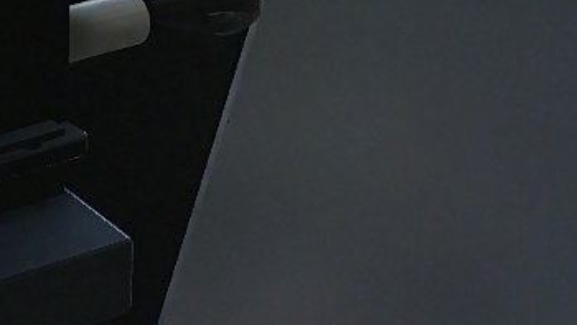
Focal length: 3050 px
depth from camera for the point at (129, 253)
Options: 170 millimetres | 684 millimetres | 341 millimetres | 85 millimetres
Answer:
684 millimetres
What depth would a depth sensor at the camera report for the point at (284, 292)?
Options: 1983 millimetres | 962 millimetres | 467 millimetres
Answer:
962 millimetres
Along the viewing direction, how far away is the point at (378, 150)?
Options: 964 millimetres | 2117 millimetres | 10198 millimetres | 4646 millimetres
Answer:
964 millimetres
